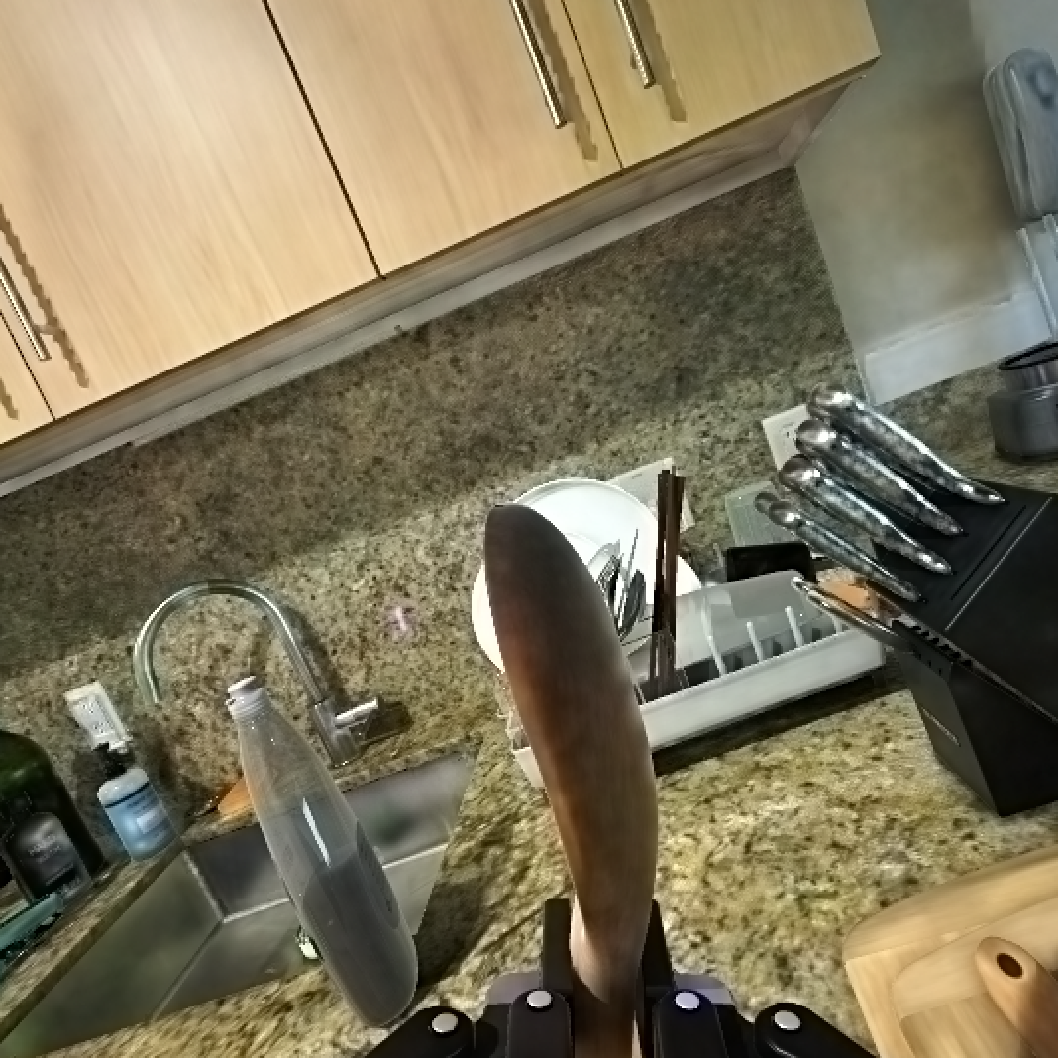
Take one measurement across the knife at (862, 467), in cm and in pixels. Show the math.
Real size ≈ 13.4 cm
Opposite edges: (802, 424), (958, 536)
Size in pixels = √((958 − 802)² + (536 − 424)²) = 192 px
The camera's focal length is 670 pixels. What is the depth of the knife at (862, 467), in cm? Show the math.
Distance from the camera = focal length × real size / size in pixels = 670 × 13.4 / 192 = 46.8 cm
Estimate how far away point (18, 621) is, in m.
1.123
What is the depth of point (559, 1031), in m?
0.127
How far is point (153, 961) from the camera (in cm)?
92.1
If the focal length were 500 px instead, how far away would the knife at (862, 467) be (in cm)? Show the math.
Distance from the camera = focal length × real size / size in pixels = 500 × 13.4 / 192 = 34.9 cm
